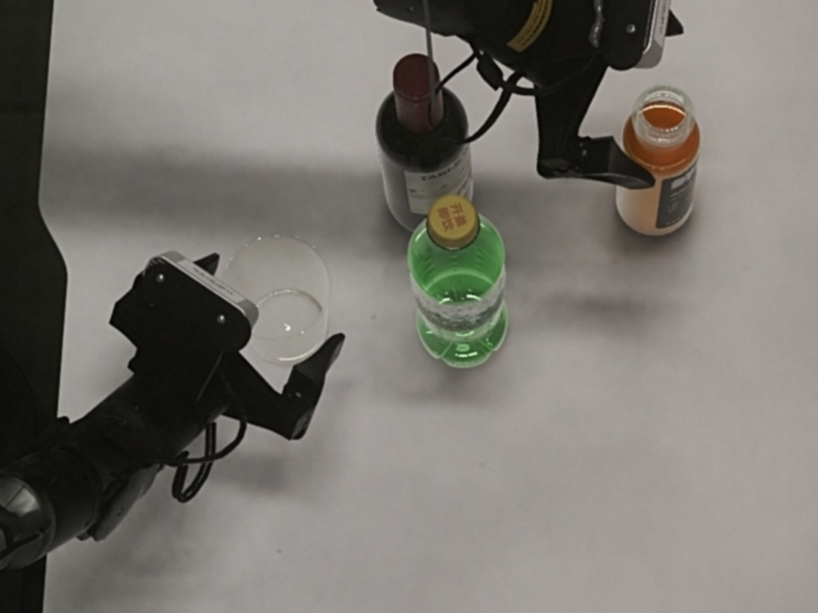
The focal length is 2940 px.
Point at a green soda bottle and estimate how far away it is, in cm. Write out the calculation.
Pixel: (437, 261)
Edges: (411, 283), (505, 278)
Span in pixels = √((505 - 411)² + (283 - 278)²) = 94 px
Physical span ≈ 6.1 cm
Distance = focal length × physical span / span in pixels = 2940 × 6.1 / 94 = 190.8 cm
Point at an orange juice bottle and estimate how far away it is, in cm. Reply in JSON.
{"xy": [658, 142], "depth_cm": 190.4}
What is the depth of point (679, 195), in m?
1.99
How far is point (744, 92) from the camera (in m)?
2.10
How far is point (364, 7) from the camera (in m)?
2.11
